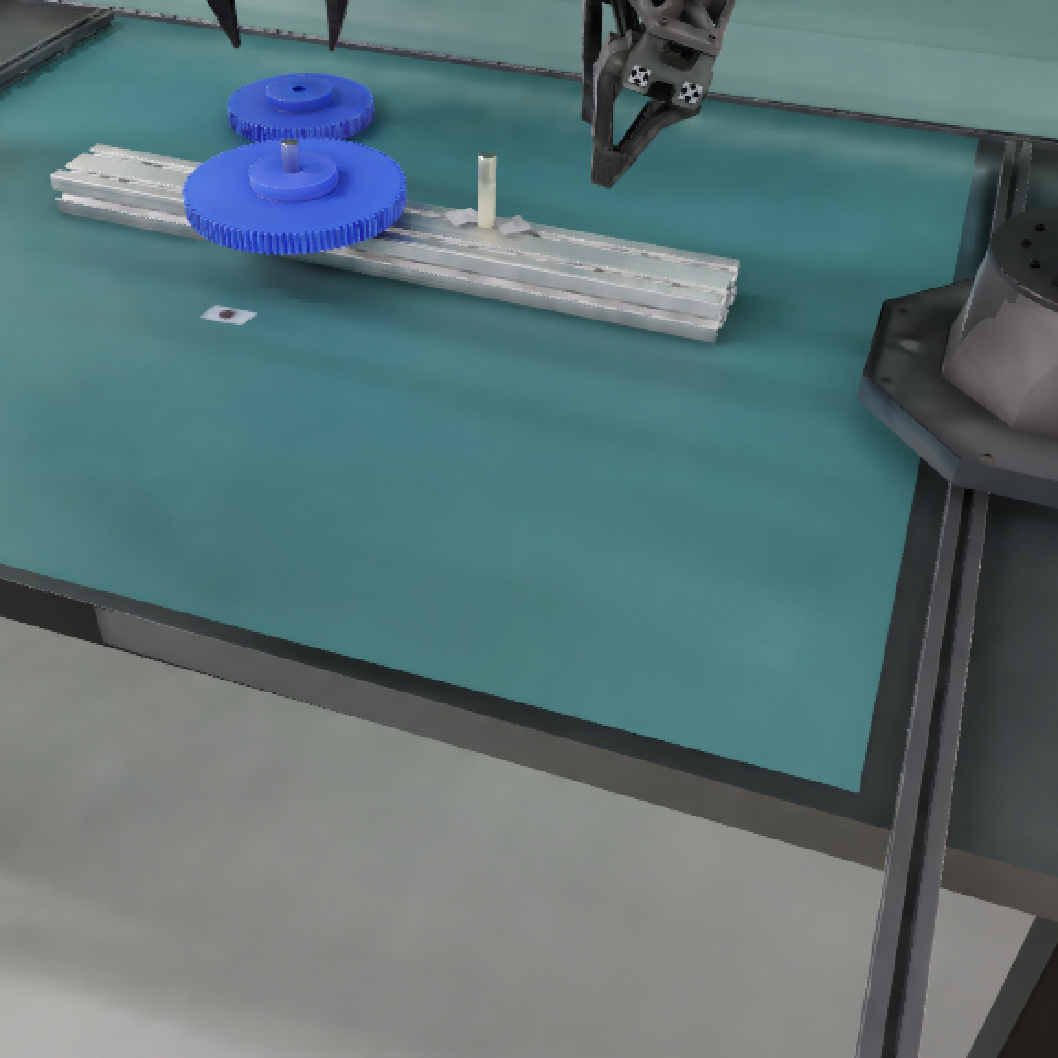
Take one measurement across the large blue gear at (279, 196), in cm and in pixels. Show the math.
Real size ~ 15.1 cm
Edges: (182, 196), (405, 196)
Apparent size = 405 - 182 = 223 px
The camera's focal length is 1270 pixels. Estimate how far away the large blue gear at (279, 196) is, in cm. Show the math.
Depth = focal length * real size / apparent size = 1270 * 15.1 / 223 = 86.0 cm
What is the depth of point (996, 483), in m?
0.668
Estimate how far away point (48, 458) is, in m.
0.719
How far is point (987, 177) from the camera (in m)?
1.009
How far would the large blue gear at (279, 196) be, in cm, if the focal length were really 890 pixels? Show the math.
Depth = focal length * real size / apparent size = 890 * 15.1 / 223 = 60.3 cm
